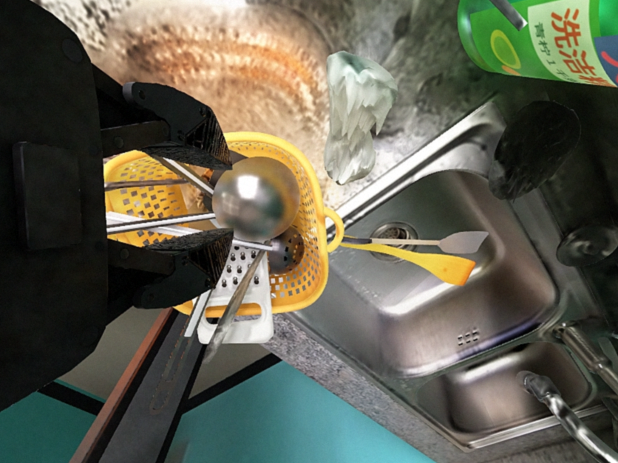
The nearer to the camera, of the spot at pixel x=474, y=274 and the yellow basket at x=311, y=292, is the yellow basket at x=311, y=292.
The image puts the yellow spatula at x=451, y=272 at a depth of 62 centimetres.
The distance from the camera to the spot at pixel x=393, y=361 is 62 centimetres.
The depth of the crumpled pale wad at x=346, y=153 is 31 centimetres.
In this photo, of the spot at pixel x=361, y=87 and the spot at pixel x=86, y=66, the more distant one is the spot at pixel x=361, y=87.
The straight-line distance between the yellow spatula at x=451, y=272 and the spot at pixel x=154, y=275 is 64 centimetres.
